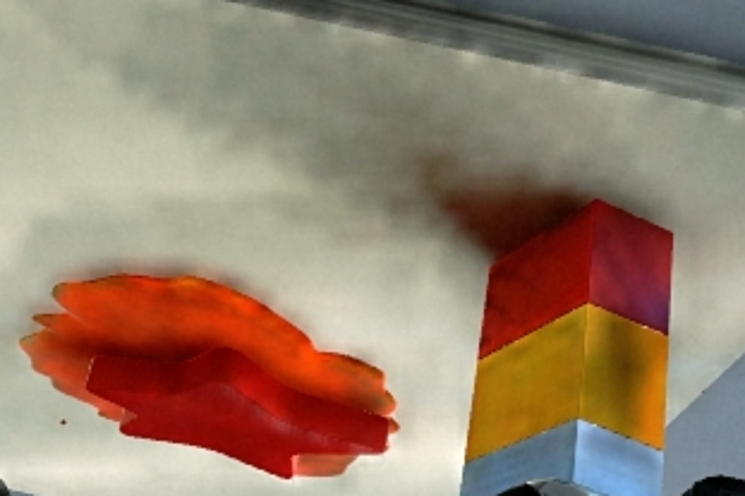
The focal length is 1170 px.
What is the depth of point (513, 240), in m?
0.208
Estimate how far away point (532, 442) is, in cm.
18.1
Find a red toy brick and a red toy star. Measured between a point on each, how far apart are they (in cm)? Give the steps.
Red toy brick: pixel (624, 248), depth ≈ 18.8 cm
Red toy star: pixel (214, 398), depth ≈ 27.1 cm
Difference in the image plane ≈ 7.8 cm
Depth difference = 27.1 - 18.8 = 8.3 cm
Straight-line distance = √(difference in the image plane² + depth difference²) = √(7.8² + 8.3²) = 11.4 cm
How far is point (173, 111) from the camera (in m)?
0.196
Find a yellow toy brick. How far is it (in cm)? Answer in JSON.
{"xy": [624, 398], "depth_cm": 17.7}
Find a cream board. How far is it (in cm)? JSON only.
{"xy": [92, 118], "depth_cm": 20.3}
